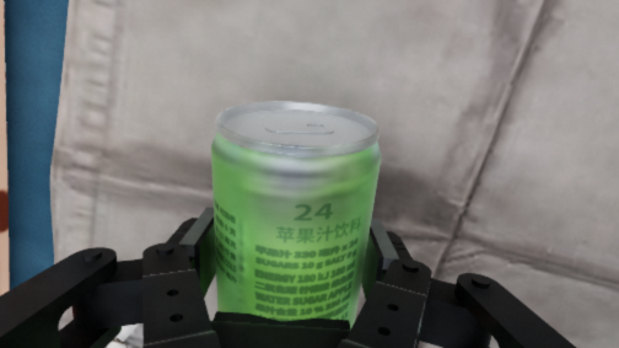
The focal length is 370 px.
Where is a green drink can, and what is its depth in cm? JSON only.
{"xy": [306, 230], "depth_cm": 10.9}
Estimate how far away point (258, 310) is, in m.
0.123
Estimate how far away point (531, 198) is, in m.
0.205
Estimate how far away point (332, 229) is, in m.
0.111
